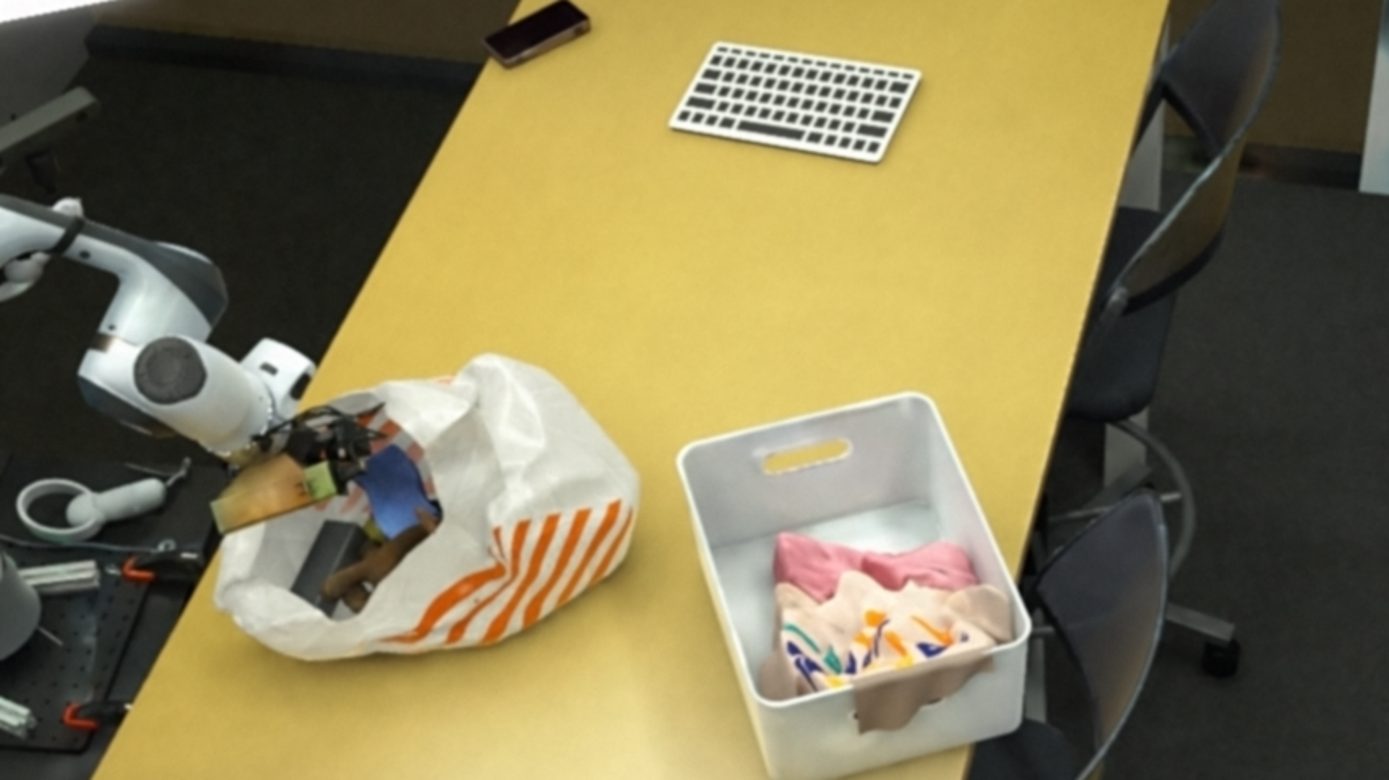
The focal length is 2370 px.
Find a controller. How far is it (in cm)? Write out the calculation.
Position in the image: (130, 497)
Edges: (22, 518), (165, 490)
Size in the image = sqrt((165 - 22)**2 + (518 - 490)**2) = 146 px
Real size ~ 17.1 cm
Depth = focal length * real size / size in the image = 2370 * 17.1 / 146 = 277.6 cm
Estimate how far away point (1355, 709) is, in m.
3.775
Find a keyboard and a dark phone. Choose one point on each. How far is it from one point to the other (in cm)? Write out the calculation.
Keyboard: pixel (846, 104), depth ~ 322.6 cm
Dark phone: pixel (537, 39), depth ~ 335.5 cm
Difference across the image ~ 45.1 cm
Depth difference = 335.5 - 322.6 = 12.9 cm
Total distance = sqrt(difference across the image**2 + depth difference**2) = sqrt(45.1**2 + 12.9**2) = 46.9 cm
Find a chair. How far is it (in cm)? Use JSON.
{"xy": [1209, 90], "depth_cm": 324.8}
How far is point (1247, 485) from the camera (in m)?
4.115
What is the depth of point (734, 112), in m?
3.230
